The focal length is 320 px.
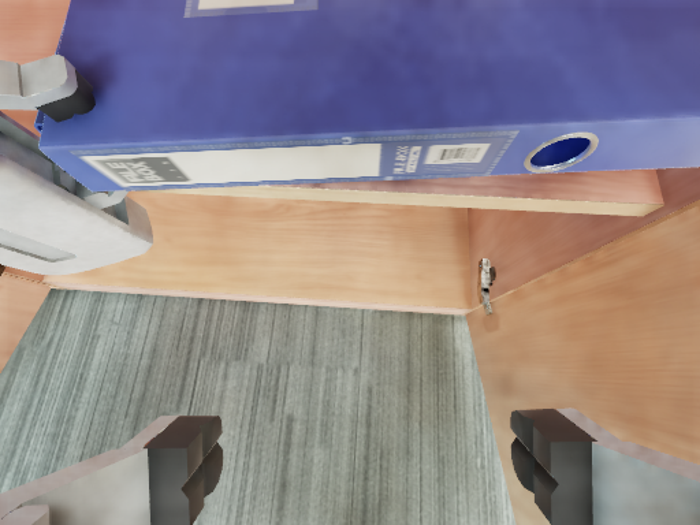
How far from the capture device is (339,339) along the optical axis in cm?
67.1

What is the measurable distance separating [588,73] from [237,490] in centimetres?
74.7

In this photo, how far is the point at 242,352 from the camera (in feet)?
2.20

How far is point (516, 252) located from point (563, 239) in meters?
0.11

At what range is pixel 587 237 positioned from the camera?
0.986 feet

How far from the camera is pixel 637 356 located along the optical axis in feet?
0.83

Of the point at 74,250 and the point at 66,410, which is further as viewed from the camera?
the point at 66,410

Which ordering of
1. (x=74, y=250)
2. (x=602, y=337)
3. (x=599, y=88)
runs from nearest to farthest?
1. (x=599, y=88)
2. (x=74, y=250)
3. (x=602, y=337)

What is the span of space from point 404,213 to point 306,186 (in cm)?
46.0

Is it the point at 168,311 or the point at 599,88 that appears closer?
the point at 599,88

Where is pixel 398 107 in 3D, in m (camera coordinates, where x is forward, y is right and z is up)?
(0.135, 0.020, 0.065)

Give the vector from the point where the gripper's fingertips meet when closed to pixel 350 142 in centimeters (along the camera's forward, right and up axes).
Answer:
(5.1, -0.4, 9.7)

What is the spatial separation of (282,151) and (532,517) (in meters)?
0.60

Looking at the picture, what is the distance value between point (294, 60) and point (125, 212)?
161 mm

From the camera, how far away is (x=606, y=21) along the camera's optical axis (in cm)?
14.3

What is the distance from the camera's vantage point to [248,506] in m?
0.59

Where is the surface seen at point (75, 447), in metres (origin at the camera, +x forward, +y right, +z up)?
(0.625, -0.532, -0.360)

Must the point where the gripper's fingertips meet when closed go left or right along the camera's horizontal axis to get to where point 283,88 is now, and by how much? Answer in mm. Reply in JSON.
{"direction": "left", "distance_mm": 33}

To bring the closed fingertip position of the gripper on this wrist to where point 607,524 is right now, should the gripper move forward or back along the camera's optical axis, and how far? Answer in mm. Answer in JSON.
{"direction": "back", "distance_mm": 22}

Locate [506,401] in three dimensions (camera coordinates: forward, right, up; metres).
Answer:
(0.496, 0.241, -0.214)

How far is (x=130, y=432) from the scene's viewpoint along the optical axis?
0.63 m

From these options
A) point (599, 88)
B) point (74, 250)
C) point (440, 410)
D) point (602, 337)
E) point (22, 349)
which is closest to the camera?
point (599, 88)

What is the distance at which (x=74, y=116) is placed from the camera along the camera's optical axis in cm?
14.1

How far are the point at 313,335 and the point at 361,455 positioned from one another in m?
0.24

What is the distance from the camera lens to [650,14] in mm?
143

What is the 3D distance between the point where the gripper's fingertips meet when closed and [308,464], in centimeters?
62.2
